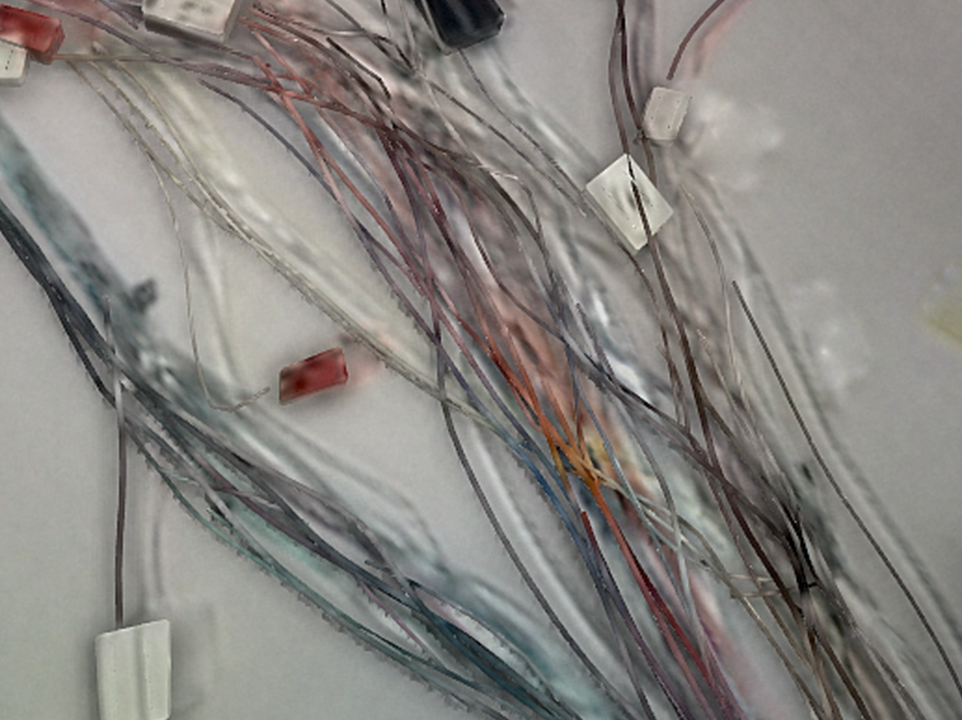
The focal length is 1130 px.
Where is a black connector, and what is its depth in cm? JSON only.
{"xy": [462, 17], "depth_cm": 38.2}
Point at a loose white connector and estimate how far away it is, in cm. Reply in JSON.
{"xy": [618, 201], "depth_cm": 36.9}
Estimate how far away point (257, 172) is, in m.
0.360
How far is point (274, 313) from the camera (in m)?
0.343
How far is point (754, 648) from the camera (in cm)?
33.1
